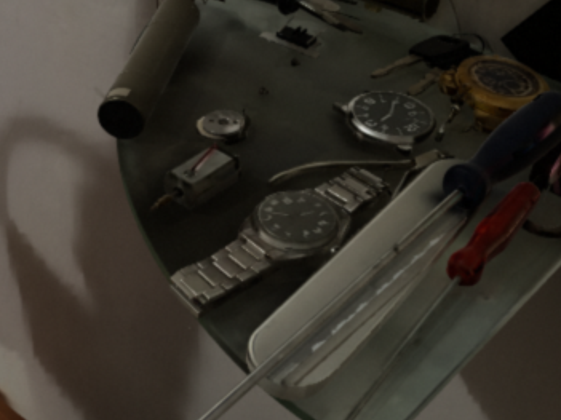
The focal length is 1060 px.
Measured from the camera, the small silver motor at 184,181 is 45.5 cm away.
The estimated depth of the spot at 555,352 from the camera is 68.8 cm.
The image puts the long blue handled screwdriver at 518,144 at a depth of 47.2 cm.
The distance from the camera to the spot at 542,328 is 68.5 cm.
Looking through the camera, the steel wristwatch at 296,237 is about 43.4 cm away.
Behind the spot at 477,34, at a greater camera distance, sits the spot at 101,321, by 43.6 cm.
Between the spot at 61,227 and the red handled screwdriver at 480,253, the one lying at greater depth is the spot at 61,227.
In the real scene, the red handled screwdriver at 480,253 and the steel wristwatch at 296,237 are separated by 7.6 cm, point to point.
